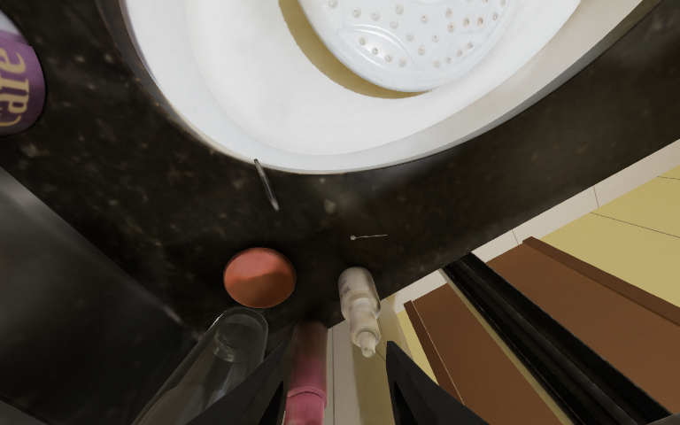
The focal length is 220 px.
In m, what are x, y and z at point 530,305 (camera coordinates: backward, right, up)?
(-0.434, 0.381, -0.185)

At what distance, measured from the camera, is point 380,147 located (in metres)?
0.214

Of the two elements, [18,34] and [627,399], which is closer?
[18,34]

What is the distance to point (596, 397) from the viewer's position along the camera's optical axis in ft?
0.988

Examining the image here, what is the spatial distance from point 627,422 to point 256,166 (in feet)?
1.719

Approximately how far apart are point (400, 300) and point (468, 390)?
52.2 centimetres

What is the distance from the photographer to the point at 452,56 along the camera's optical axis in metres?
0.171

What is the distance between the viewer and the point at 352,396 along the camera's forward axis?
1.368 feet

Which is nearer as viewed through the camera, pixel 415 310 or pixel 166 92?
pixel 166 92

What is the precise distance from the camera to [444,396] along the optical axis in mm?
60

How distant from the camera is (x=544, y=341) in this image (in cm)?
37.7

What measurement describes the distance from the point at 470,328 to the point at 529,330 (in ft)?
2.374

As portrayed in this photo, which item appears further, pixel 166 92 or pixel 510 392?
pixel 510 392

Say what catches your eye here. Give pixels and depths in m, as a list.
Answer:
- reddish-orange disc [273,282]: 0.175 m
- slender tapered stick [267,190]: 0.159 m
- white dropper bottle [355,280]: 0.170 m

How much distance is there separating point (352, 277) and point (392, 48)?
175 millimetres

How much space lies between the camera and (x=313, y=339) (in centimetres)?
17.9

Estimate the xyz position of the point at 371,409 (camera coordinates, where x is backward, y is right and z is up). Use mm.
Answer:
(-451, 65, -409)

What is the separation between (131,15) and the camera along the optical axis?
14.8 cm
